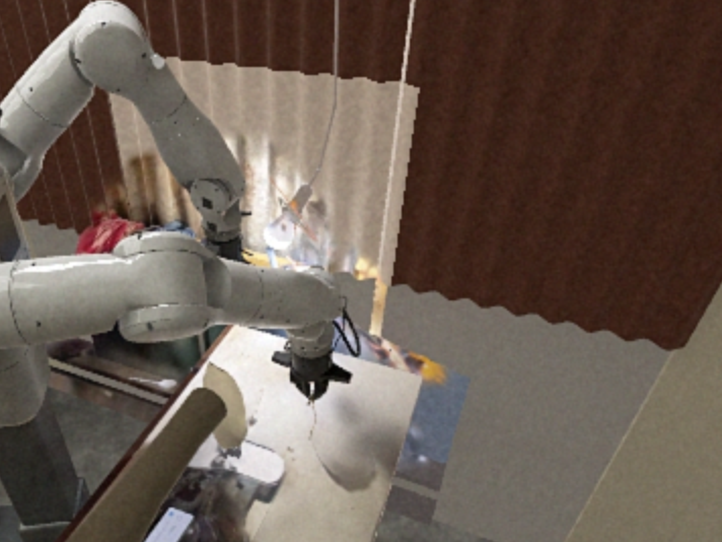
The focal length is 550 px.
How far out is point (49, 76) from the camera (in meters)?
0.758

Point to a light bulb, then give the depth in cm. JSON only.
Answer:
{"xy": [282, 236], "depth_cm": 117.1}

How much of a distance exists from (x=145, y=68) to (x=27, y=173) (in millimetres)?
261

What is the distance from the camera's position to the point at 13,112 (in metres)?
0.773

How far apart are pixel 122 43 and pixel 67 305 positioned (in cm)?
42.8

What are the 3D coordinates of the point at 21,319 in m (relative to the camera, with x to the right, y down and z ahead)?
(-0.342, 0.048, 0.509)

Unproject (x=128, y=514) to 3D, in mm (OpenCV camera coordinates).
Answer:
(-295, 312, 653)

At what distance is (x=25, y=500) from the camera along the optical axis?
36.57 inches

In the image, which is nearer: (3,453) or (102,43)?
(102,43)

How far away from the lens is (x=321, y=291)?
80.5cm

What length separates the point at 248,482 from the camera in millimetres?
986

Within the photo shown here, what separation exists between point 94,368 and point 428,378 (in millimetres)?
1065

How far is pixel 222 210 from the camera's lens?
3.261ft

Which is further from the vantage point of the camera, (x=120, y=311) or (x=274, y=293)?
(x=274, y=293)

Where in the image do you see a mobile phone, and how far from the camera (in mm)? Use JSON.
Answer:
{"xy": [169, 522], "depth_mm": 889}

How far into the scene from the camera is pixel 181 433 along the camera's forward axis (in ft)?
2.533

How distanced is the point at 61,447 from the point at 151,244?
652 mm

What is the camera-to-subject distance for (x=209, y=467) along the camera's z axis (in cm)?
99.7

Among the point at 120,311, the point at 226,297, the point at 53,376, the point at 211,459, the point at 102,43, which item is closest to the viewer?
the point at 120,311
